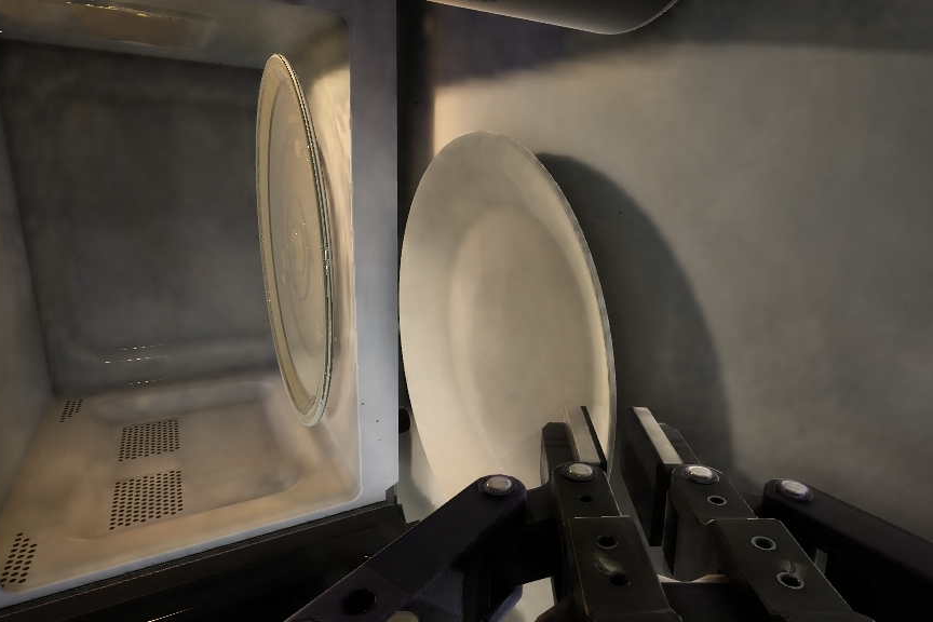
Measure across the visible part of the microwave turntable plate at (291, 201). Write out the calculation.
Real size ~ 24.7 cm
Opposite edges: (278, 54), (312, 425)
Size in the image = sqrt((312 - 278)**2 + (425 - 54)**2) = 373 px
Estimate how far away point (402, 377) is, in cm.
39.5
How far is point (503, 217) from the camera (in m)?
0.24
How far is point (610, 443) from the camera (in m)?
0.17
